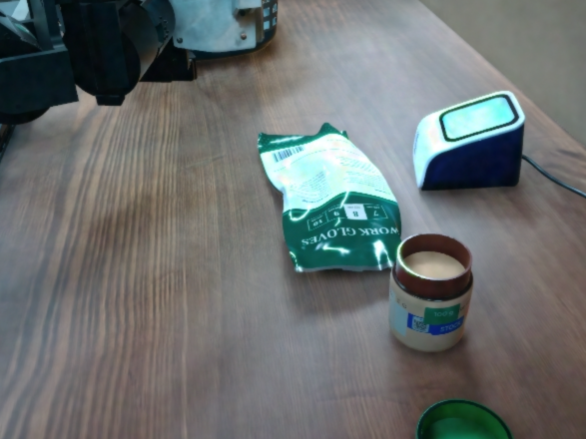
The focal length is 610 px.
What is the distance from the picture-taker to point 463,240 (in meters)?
0.628

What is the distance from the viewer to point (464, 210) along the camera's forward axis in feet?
2.201

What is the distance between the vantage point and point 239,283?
0.591 m

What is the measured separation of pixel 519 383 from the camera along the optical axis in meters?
0.483

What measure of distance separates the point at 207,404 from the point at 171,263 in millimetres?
181

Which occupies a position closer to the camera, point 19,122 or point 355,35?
point 19,122

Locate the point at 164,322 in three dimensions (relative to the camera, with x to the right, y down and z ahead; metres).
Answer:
(-0.118, 0.094, 0.553)

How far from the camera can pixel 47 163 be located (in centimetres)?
79.1

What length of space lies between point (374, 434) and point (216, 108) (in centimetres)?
57.9

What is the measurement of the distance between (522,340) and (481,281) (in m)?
0.076

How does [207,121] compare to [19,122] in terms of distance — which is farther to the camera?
[207,121]

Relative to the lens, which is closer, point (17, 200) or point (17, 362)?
point (17, 362)

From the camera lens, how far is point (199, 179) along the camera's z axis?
745 mm

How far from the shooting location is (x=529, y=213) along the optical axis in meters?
0.661

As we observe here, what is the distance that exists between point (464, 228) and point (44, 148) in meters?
0.561

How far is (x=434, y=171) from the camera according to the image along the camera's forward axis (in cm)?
67.5

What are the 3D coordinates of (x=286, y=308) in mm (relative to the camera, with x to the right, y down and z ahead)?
(-6, 83, 561)
